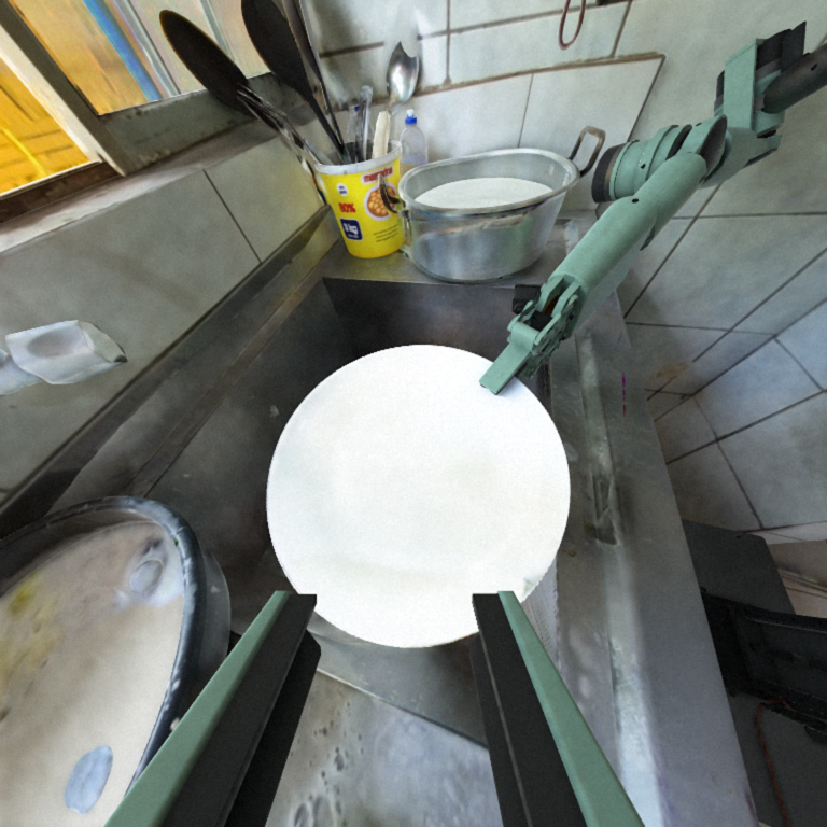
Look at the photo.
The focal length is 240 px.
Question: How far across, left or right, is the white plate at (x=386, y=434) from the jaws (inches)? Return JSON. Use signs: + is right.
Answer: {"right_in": -0.9}

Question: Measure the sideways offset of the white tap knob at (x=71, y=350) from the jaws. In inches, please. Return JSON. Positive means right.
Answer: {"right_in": -10.1}

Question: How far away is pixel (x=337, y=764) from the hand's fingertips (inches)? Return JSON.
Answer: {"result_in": 9.4}

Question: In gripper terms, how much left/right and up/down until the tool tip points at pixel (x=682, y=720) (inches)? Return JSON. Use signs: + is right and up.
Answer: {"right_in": 7.8, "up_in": -6.8}

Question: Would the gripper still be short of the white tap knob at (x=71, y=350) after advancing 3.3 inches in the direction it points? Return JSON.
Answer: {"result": true}

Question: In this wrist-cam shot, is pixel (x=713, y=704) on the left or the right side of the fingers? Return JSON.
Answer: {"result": "right"}

